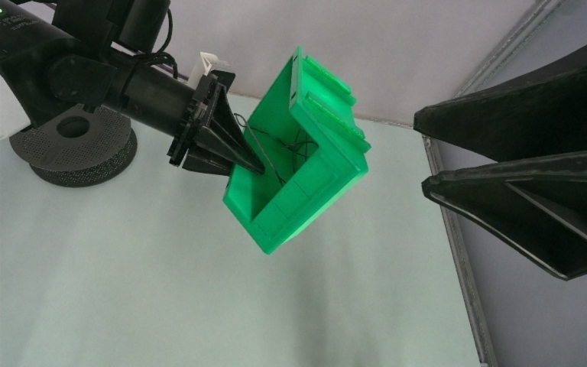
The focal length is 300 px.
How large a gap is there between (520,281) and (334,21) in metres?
0.694

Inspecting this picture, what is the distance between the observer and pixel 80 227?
1.830 feet

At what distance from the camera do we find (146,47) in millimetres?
284

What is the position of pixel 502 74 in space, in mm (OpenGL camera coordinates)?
(529, 276, -753)

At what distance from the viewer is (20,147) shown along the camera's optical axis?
53.8 centimetres

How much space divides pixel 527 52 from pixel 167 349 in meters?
0.975

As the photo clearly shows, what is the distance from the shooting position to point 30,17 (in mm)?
207

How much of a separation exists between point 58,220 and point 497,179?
26.82 inches

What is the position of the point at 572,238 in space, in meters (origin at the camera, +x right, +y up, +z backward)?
(0.131, -0.026, -0.140)

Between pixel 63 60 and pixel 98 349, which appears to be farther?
pixel 98 349

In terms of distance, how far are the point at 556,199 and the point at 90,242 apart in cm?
65.2

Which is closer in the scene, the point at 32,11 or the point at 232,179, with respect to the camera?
the point at 232,179

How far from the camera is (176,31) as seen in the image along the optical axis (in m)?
0.694

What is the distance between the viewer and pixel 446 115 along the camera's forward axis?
0.561 feet

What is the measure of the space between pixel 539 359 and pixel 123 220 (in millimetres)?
851

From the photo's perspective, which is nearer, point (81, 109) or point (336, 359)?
point (336, 359)

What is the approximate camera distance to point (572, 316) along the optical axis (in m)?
0.532

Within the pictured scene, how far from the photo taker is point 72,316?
0.489m

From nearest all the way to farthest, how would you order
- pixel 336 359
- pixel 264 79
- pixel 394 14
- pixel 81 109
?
pixel 336 359, pixel 81 109, pixel 394 14, pixel 264 79

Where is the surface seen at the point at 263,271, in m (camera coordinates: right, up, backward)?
(-0.061, -0.177, -0.597)

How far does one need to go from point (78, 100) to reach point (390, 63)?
708 mm

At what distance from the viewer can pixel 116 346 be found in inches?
19.02

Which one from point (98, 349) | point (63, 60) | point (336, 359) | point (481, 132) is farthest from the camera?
point (336, 359)
